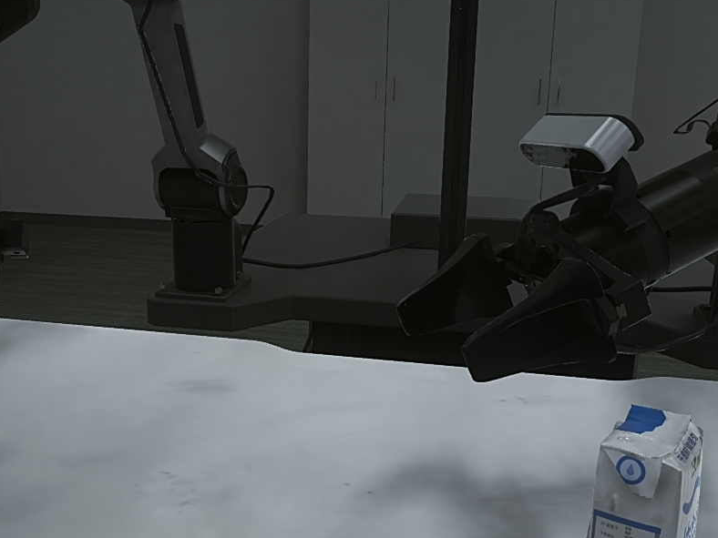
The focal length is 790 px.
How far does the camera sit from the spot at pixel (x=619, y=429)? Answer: 15.6 inches.
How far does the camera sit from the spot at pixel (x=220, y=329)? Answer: 35.8 inches.
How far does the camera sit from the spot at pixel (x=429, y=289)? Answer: 19.4 inches.
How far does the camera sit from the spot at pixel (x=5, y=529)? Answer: 19.0 inches.
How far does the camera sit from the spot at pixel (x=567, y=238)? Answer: 17.5 inches.
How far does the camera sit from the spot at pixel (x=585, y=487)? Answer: 21.8 inches.
